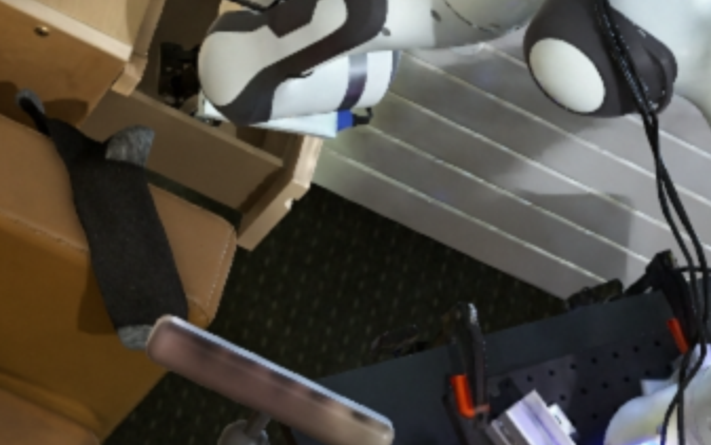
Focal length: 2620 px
closest between the black sock @ [123, 214] and the spot at [347, 148]: the black sock @ [123, 214]
the spot at [110, 408] z-depth: 8.2 ft
the spot at [490, 321] camera depth: 11.0 ft
